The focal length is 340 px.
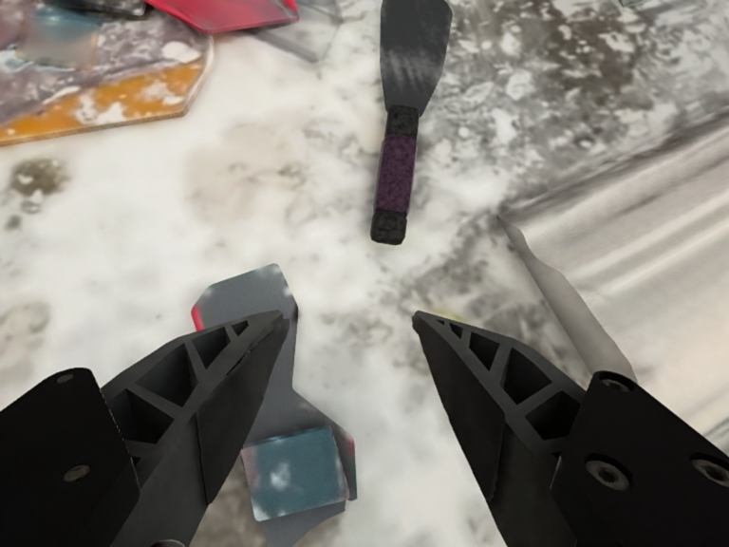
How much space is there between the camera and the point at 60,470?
0.04 meters

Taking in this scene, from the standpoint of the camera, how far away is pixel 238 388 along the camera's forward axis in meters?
0.08

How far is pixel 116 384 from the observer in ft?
0.23

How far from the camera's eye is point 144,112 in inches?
7.25

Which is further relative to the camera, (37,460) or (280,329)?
(280,329)

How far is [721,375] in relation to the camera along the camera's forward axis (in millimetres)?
154

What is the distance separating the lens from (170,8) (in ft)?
0.62

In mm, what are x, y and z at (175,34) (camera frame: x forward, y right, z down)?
(196, -110, -139)

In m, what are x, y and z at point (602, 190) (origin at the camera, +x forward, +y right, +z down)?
(0.182, 0.128, -0.045)

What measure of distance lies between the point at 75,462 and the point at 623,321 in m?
0.19

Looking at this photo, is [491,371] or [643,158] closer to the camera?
[491,371]

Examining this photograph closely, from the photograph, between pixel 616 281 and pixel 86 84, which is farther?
pixel 86 84

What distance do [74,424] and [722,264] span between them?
242 mm

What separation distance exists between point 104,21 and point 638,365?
330 mm

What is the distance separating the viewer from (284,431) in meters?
0.16

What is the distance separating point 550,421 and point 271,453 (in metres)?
0.12

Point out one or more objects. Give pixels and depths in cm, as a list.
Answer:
- black putty knife (424,43): 20.7 cm
- small blue block (272,479): 14.5 cm

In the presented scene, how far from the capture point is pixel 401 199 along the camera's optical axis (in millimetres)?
171
